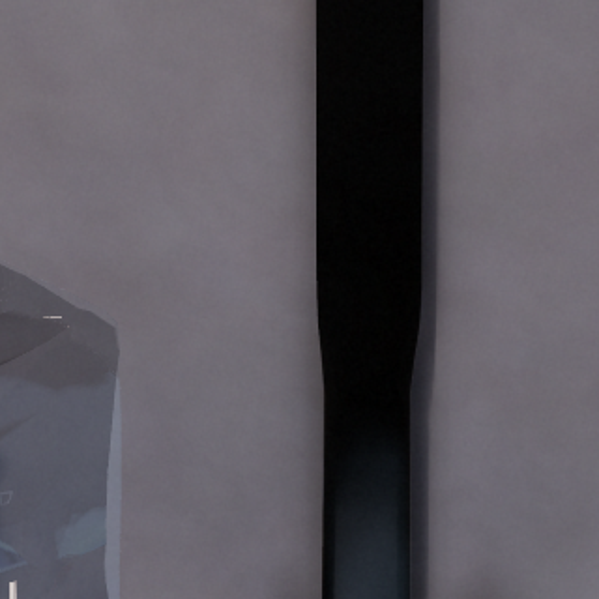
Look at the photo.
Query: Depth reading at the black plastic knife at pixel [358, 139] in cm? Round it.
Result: About 7 cm.
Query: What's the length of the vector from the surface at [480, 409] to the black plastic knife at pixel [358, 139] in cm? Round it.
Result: About 5 cm apart.
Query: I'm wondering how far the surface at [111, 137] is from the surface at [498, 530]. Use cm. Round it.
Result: Straight line: 9 cm.
